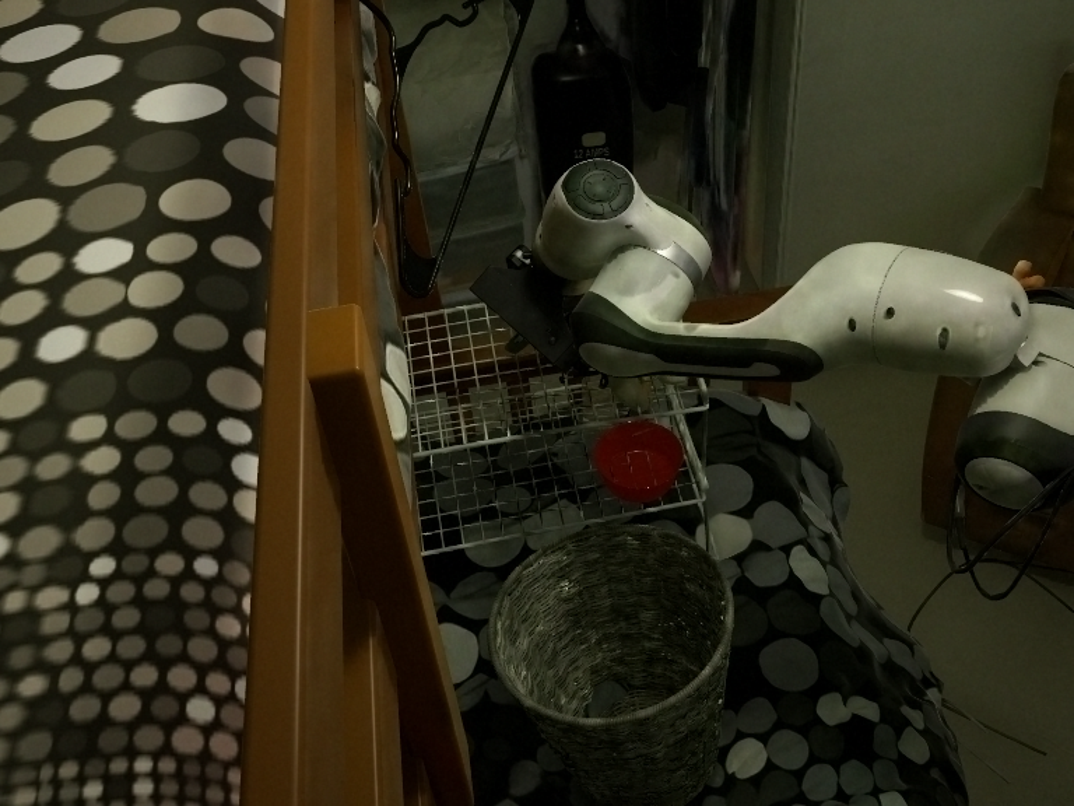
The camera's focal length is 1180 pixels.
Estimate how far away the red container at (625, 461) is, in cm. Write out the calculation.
Real span ~ 11.7 cm
Edge pixels: (594, 461), (682, 461)
Span in the image = 682 - 594 = 88 px
Distance = focal length * real span / span in the image = 1180 * 11.7 / 88 = 156.9 cm
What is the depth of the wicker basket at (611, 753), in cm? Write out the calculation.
Real span ~ 26.3 cm
Edge pixels: (488, 649), (726, 677)
Span in the image = sqrt((726 - 488)**2 + (677 - 649)**2) = 240 px
Distance = focal length * real span / span in the image = 1180 * 26.3 / 240 = 129.3 cm
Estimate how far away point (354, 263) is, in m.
0.805
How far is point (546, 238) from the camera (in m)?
1.215
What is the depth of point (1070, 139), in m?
2.349
